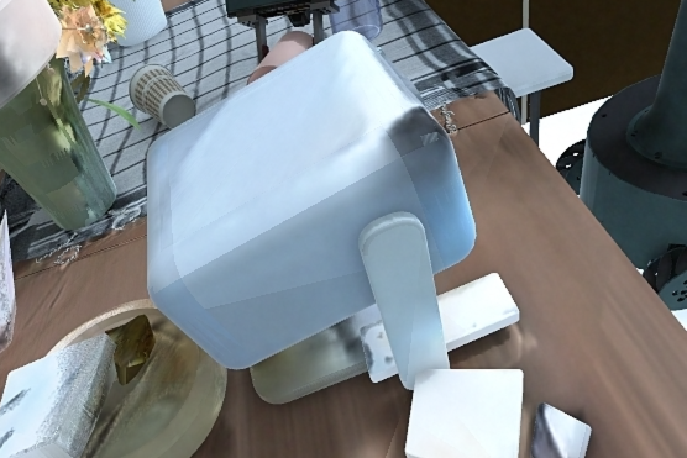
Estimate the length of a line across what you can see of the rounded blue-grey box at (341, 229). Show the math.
True size: about 16.9 cm
Edges: (178, 326), (457, 162)
Size in pixels = sqrt((457 - 178)^2 + (326 - 162)^2) = 324 px
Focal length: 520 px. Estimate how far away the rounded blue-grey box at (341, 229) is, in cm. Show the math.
Distance = focal length * true size / size in pixels = 520 * 16.9 / 324 = 27.1 cm
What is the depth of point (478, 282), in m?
0.39
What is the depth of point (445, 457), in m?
0.31
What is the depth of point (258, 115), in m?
0.33
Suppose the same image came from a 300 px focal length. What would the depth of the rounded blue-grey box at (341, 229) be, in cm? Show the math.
Distance = focal length * true size / size in pixels = 300 * 16.9 / 324 = 15.6 cm
